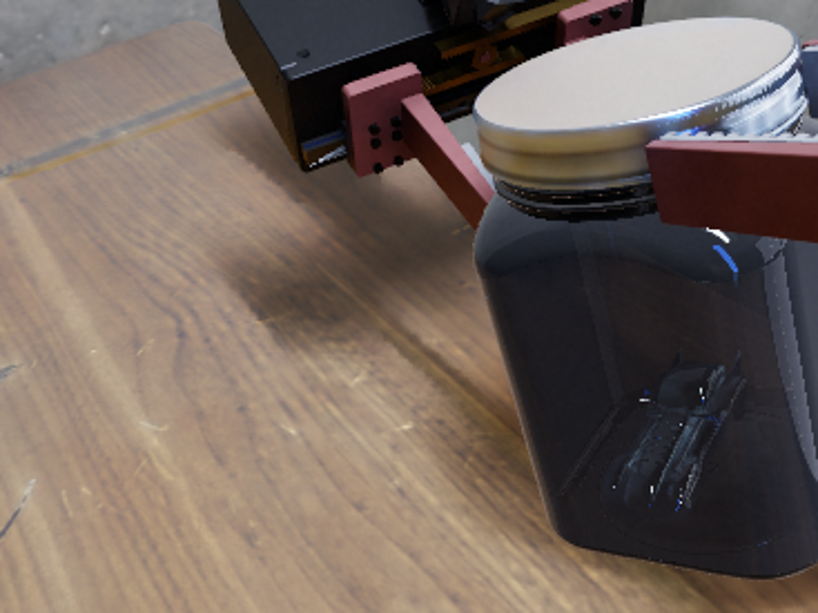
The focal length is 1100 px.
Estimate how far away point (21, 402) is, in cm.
47.3
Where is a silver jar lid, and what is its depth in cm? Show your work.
Location: (618, 92)
Edge pixels: (479, 137), (804, 72)
Span in pixels = sqrt((804 - 479)**2 + (137 - 72)**2) = 331 px
True span ~ 7.8 cm
Distance = focal length * true span / span in pixels = 1100 * 7.8 / 331 = 25.9 cm
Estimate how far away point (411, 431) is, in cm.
39.6
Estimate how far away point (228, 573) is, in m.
0.353
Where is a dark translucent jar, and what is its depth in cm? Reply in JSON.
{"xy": [707, 346], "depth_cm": 26.0}
